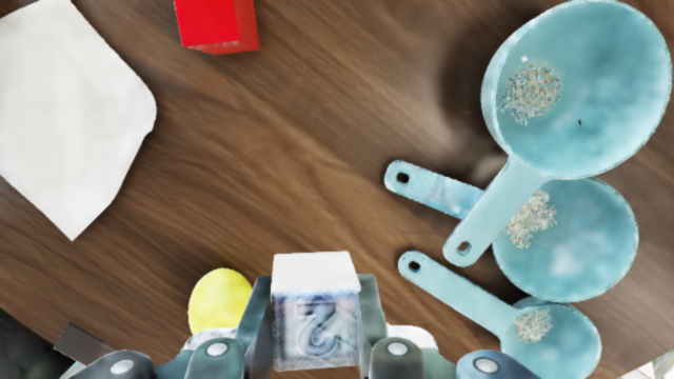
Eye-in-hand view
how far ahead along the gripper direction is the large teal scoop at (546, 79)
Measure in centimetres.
Approx. 14.3 cm

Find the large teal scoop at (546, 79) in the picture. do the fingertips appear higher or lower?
Lower

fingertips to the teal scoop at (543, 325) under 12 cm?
No

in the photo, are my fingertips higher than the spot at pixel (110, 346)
Yes

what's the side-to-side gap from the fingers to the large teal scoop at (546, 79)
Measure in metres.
0.138 m to the right

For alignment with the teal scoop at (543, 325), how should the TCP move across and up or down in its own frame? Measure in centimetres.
15.8 cm to the right, 10.2 cm down

